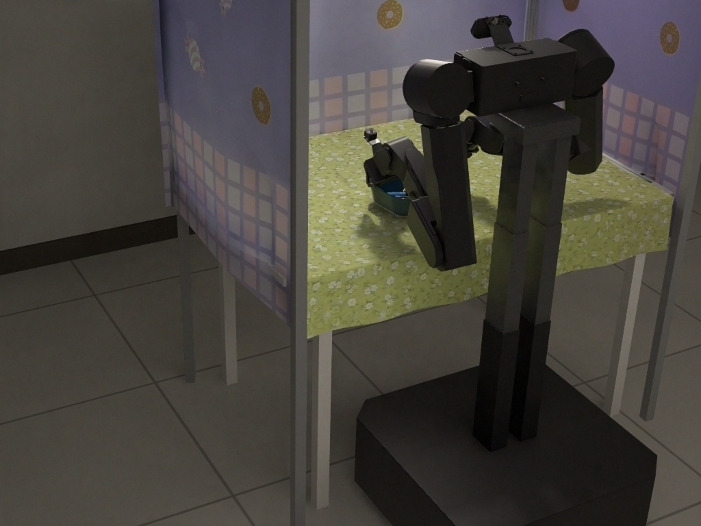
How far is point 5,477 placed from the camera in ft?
10.40

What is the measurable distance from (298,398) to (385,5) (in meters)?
1.25

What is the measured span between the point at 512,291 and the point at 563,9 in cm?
117.5

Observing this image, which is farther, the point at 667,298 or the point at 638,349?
the point at 638,349

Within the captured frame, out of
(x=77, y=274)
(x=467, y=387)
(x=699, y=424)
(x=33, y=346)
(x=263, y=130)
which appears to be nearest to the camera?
(x=263, y=130)

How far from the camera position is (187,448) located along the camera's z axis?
3300mm

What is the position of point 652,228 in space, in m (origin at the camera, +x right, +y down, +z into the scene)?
(0.818, -0.094, 3.136)

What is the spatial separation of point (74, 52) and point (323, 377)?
1.69 metres

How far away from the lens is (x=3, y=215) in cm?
406.6

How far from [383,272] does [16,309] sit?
1698 millimetres

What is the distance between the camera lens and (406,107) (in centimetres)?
354.7

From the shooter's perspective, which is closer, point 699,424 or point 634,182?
point 634,182

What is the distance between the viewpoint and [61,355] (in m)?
3.71

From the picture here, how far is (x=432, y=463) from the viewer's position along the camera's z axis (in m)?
2.88

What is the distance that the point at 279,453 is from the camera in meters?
3.29

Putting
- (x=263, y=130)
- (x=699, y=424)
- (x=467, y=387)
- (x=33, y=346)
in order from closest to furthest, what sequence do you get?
(x=263, y=130), (x=467, y=387), (x=699, y=424), (x=33, y=346)

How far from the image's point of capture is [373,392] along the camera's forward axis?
3.56 meters

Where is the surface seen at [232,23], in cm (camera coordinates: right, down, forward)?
(-26.8, -54.2, 262.3)

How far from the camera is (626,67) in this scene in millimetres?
3289

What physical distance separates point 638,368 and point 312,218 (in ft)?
4.47

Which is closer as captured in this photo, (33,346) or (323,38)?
(323,38)

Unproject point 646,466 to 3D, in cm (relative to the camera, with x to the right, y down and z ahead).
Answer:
(74.0, 50.7, 289.5)

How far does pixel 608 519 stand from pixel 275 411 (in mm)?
1075
